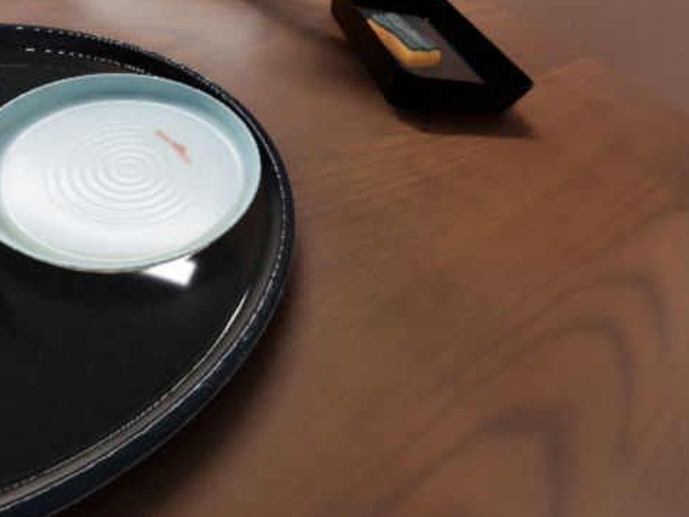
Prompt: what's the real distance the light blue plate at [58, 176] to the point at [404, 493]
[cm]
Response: 27.6

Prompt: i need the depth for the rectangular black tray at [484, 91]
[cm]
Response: 44.4

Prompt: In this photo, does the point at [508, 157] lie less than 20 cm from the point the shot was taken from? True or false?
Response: False

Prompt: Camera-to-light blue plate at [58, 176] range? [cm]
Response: 23.2

